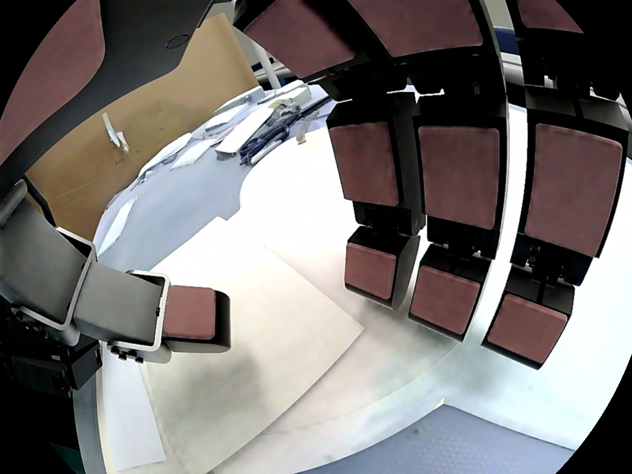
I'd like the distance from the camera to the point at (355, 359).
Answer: 101 mm
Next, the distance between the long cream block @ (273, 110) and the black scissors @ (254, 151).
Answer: 128 mm
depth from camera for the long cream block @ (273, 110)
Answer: 363 mm
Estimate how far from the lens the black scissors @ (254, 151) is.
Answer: 293 mm
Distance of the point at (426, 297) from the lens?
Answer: 77 mm
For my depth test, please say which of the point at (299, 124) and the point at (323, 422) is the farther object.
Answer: the point at (299, 124)
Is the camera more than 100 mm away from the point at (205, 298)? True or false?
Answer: false
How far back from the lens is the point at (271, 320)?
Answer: 120 mm
